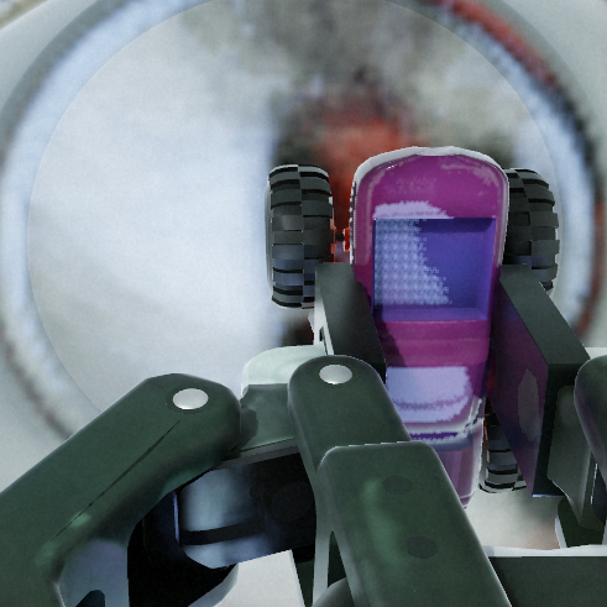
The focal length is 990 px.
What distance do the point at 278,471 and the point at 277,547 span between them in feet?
0.036

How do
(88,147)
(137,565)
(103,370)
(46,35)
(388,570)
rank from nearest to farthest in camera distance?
(388,570) < (137,565) < (46,35) < (88,147) < (103,370)

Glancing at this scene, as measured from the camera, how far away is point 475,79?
0.622ft

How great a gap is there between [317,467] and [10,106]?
0.353 feet

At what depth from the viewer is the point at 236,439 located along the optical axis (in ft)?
0.389

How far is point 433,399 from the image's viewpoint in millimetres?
162

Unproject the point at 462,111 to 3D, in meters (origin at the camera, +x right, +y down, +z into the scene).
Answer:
(0.031, -0.038, 0.192)

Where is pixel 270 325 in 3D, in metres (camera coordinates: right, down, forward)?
(-0.007, 0.005, 0.209)

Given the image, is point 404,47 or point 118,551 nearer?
point 118,551

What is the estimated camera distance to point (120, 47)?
0.183 metres

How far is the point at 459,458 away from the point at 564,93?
72mm

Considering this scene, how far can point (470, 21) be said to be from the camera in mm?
184

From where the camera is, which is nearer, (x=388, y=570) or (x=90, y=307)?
(x=388, y=570)

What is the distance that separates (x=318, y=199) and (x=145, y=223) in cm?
4.1

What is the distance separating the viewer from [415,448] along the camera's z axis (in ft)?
0.338

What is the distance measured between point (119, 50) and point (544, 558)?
12.6 centimetres

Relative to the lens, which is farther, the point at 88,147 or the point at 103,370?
the point at 103,370

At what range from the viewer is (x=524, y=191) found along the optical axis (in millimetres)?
179

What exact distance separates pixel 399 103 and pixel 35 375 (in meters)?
0.095

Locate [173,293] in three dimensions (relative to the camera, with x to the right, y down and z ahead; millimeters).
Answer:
(-27, -2, 205)

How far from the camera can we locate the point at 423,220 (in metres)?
0.157

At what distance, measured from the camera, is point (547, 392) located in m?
0.136

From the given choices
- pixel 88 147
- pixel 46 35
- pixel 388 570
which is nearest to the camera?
pixel 388 570
